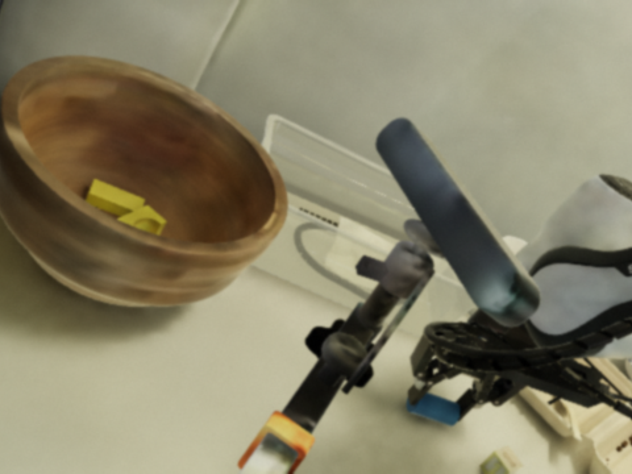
distance from camera to the round wooden bowl at <242, 211> in cm? Answer: approximately 96.0 centimetres
Determine the distance from the wooden cube at <497, 464> to point <302, 306>. Give it in cm. Answer: approximately 29.6 centimetres
Which has the larger distance to the camera, the blue cylinder at <432, 411> or point <78, 411>? Answer: the blue cylinder at <432, 411>
How far into the scene is the wooden cube at <497, 464>, counting from the camera in cm? Answer: approximately 96.6 centimetres
Tell me how far into the scene point <116, 253> sits, measured from the camera. Give it in cm. Answer: approximately 75.7 centimetres
How far back is point <302, 306> relative to point <537, 358>, as seen by the camera in cm? Answer: approximately 40.3 centimetres
Roughly how far is point <79, 8> from the round wooden bowl at <242, 211> in the actual scene in cm? Answer: approximately 34.3 centimetres
